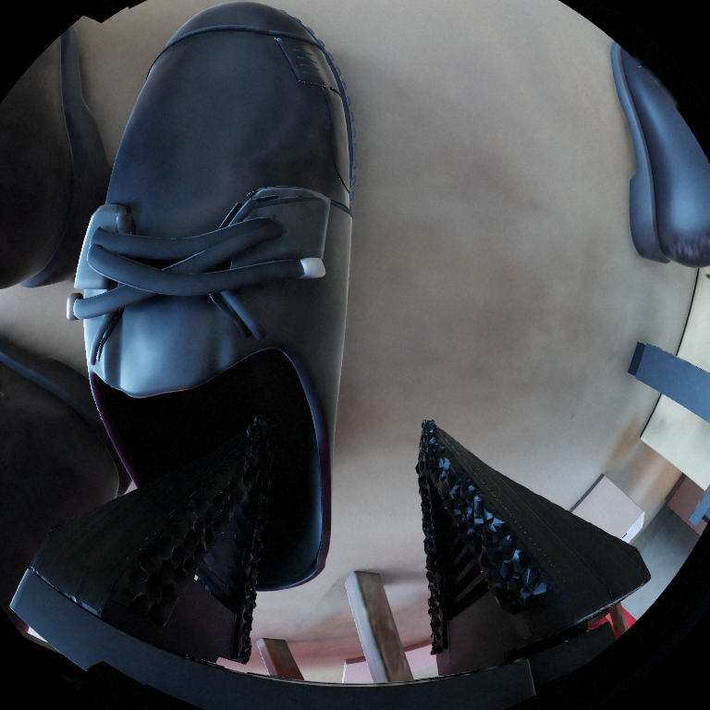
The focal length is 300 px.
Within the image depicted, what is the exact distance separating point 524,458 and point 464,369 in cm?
13.6

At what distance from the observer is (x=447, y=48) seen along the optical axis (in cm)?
10.3

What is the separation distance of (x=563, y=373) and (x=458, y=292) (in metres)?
0.135

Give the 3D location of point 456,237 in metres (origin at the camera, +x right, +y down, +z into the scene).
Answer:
(0.055, -0.064, 0.148)

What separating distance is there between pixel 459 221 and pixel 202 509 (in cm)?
16.6

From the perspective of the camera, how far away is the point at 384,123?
0.118m

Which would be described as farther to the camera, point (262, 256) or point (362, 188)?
point (362, 188)

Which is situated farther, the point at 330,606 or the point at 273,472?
the point at 330,606

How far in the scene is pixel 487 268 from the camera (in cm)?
15.9

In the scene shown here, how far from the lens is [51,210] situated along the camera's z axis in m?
0.061

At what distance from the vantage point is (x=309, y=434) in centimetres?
12.8

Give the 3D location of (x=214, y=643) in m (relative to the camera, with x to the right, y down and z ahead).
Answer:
(-0.032, 0.065, 0.040)

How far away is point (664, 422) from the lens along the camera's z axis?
0.945 feet

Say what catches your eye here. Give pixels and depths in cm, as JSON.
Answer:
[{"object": "brown wooden furniture", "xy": [385, 638], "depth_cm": 19.2}]

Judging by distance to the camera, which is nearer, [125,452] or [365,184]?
[125,452]

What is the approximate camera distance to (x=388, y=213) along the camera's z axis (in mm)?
136

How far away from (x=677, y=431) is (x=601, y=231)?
38.7cm

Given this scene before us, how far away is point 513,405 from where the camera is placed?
8.05 inches
